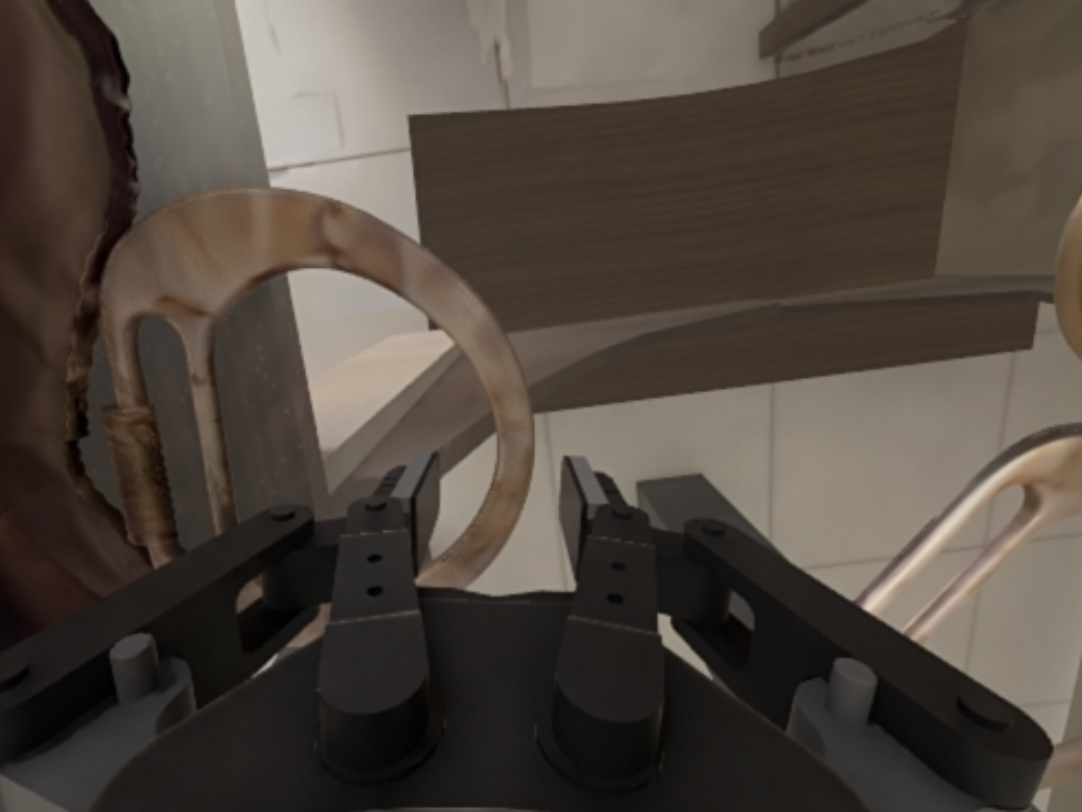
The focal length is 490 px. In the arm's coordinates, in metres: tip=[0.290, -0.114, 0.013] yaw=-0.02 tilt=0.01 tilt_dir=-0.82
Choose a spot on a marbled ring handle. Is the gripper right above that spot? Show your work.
Marbled ring handle: at (1072, 458)
Where the gripper would land: (500, 467)
Error right in the picture ~ 0.198 m
Error up in the picture ~ 0.008 m
Picture right, in the arm's axes = (cos(yaw), sin(yaw)) = (cos(-0.02), sin(-0.02)) = (1.000, -0.020)
Picture up, in the arm's axes = (-sin(yaw), cos(yaw)) = (0.020, 1.000)
Move = error right * picture right + error up * picture up = 0.198 * (1.000, -0.020) + 0.008 * (0.020, 1.000) = (0.198, 0.004) m
New position = tip + move = (0.290, -0.114) + (0.198, 0.004) = (0.488, -0.110) m
Length of the move = sqrt(0.198**2 + 0.004**2) = 0.198 m
Lined up (within 0.02 m)? 0.198 >= 0.02, so no
